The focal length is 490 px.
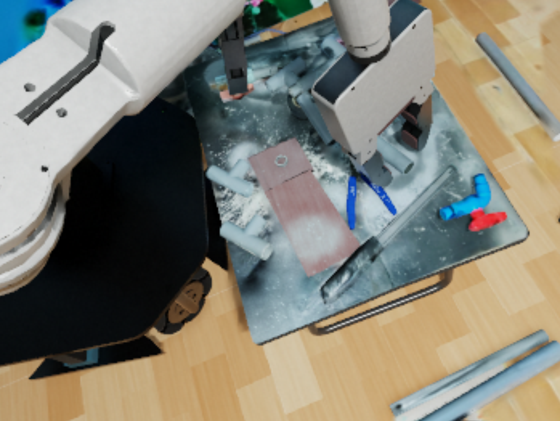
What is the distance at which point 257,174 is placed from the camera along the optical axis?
0.835 meters

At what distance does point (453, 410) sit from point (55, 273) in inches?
28.50

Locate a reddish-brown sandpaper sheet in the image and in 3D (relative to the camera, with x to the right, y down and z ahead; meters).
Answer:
(316, 224), at (0.058, 0.021, 0.771)

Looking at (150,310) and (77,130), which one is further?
(150,310)

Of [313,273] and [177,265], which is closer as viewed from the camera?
[313,273]

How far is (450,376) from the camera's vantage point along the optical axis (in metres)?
0.893

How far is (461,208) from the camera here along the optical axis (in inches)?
27.98

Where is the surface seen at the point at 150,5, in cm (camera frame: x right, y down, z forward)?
(-7.7, -12.1, 28.6)

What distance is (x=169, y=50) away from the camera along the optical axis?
29.8 cm

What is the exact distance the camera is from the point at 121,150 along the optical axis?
96.6cm

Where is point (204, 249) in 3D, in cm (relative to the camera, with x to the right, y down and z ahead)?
(-12.6, 6.5, 83.3)

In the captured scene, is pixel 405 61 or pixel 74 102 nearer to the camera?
pixel 74 102

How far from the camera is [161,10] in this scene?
0.953 feet

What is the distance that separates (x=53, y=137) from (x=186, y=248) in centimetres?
58.3

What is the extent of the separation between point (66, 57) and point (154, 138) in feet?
2.271

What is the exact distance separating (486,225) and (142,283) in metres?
0.546

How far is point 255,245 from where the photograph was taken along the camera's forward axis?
0.752 metres

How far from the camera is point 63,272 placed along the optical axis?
34.15 inches
